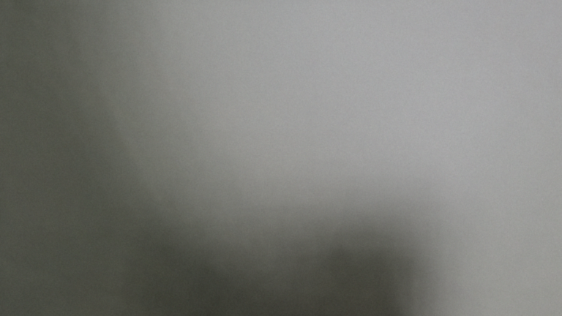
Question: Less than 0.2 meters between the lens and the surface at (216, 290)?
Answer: yes

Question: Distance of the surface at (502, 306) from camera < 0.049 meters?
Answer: no

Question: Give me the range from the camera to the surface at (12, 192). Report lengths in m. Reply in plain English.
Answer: Estimated at 0.104 meters.

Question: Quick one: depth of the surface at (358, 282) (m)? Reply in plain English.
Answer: Roughly 0.111 meters.

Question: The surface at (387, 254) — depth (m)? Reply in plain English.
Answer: 0.110 meters.

